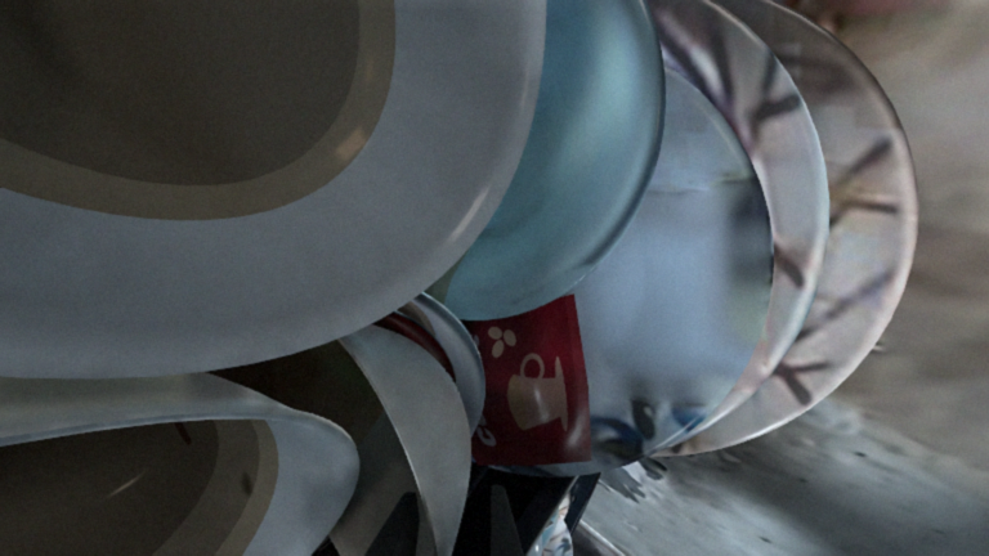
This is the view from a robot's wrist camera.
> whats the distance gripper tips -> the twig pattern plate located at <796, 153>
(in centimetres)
16.9 centimetres
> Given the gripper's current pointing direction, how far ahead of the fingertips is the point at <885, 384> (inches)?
4.0 inches
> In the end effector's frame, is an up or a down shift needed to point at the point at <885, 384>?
down
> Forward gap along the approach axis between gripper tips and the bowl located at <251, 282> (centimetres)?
0.5 centimetres
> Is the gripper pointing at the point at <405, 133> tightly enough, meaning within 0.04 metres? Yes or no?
no
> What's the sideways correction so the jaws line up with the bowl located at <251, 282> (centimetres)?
left by 4.3 centimetres
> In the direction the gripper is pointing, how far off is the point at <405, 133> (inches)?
1.8 inches
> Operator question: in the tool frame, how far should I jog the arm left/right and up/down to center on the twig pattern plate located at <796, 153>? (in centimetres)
right by 12.5 centimetres; up by 9.2 centimetres
